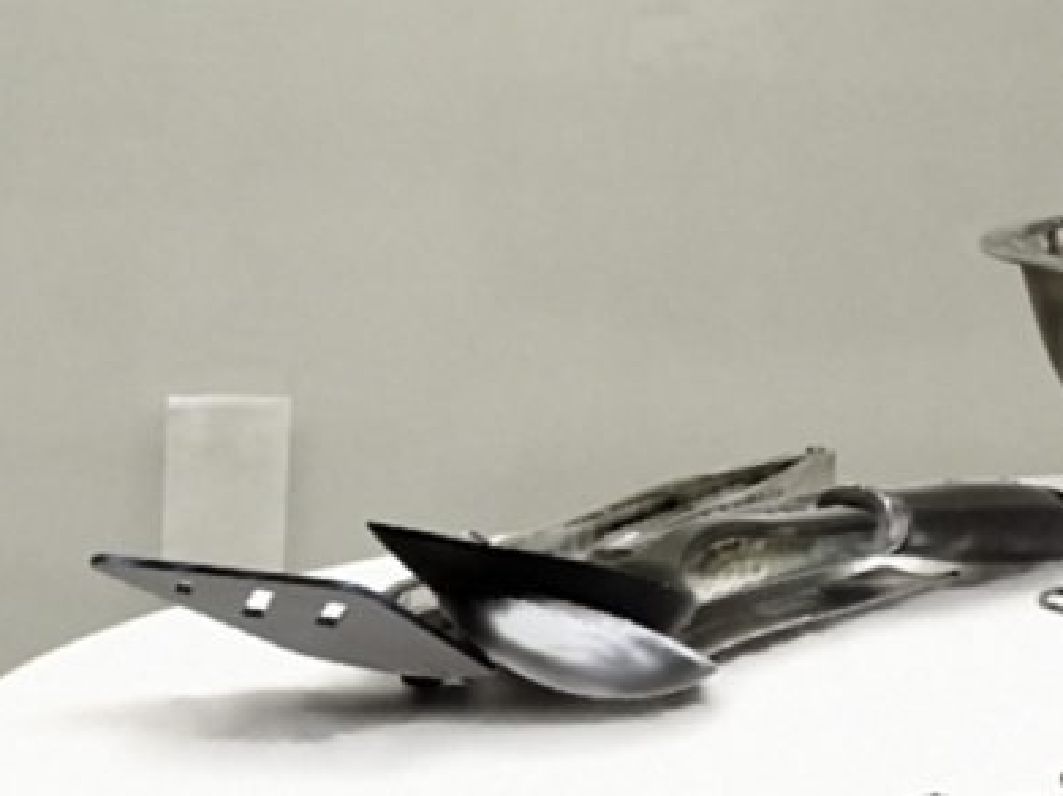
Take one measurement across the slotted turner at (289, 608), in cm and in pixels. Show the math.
Physical size ≈ 11.0 cm
Endpoints: (95, 555), (497, 665)
Size in the image = √((497 − 95)² + (665 − 555)²) = 417 px
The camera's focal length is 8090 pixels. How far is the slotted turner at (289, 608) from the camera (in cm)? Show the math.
Distance from the camera = focal length × physical size / size in the image = 8090 × 11.0 / 417 = 213.4 cm
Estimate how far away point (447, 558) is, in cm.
204.4
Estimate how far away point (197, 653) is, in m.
2.172
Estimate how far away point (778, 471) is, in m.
2.363
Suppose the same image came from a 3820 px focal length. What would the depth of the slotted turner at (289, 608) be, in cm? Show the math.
Distance from the camera = focal length × physical size / size in the image = 3820 × 11.0 / 417 = 100.8 cm
